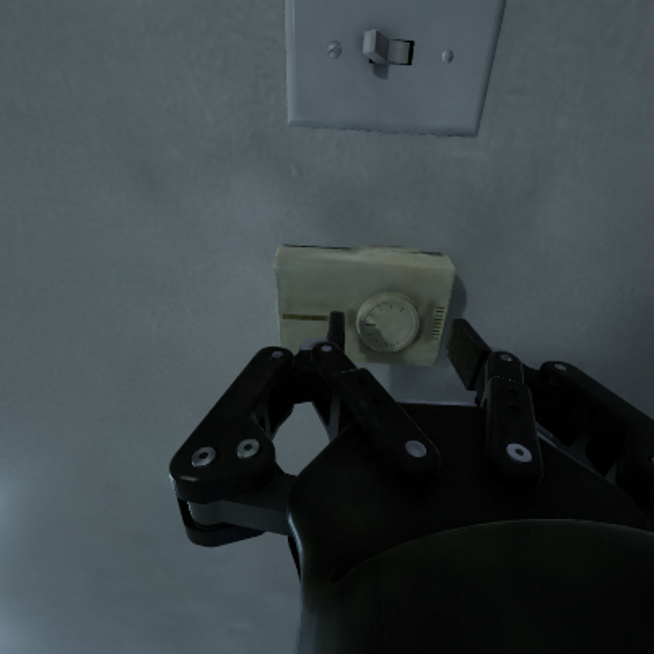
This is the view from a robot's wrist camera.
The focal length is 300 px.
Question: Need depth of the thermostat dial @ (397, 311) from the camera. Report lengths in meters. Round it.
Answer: about 0.18 meters

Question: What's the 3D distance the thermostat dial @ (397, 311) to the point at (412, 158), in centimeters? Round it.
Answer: about 10 centimeters

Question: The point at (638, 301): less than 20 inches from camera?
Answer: yes

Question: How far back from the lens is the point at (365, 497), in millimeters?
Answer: about 67 millimeters

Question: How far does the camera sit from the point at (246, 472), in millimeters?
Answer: about 71 millimeters

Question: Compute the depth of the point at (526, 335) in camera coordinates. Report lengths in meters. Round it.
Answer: about 0.23 meters

